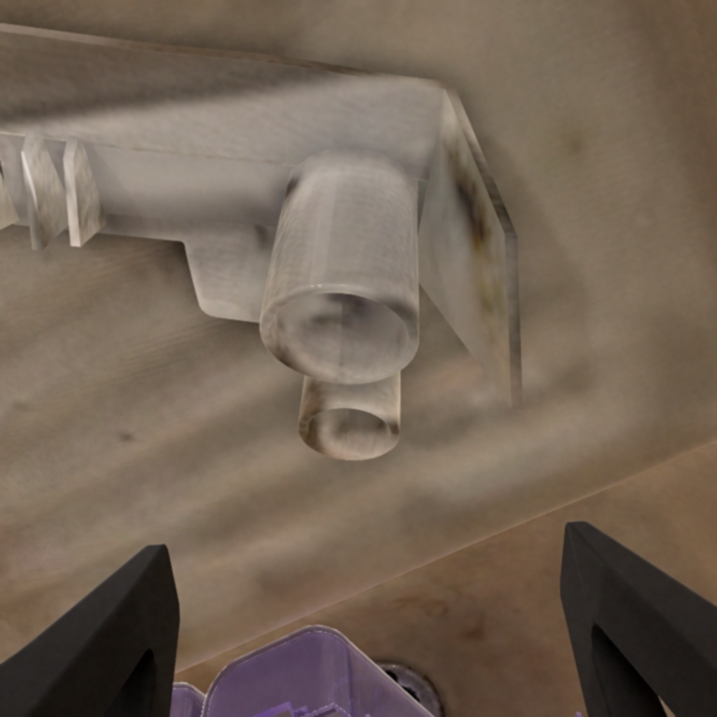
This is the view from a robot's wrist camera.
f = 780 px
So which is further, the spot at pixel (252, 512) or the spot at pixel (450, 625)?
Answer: The spot at pixel (450, 625).
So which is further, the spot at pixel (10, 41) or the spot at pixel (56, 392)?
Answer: The spot at pixel (56, 392).
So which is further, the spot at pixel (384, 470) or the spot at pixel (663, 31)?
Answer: The spot at pixel (384, 470).
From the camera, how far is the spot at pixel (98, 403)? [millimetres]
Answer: Approx. 202 mm.
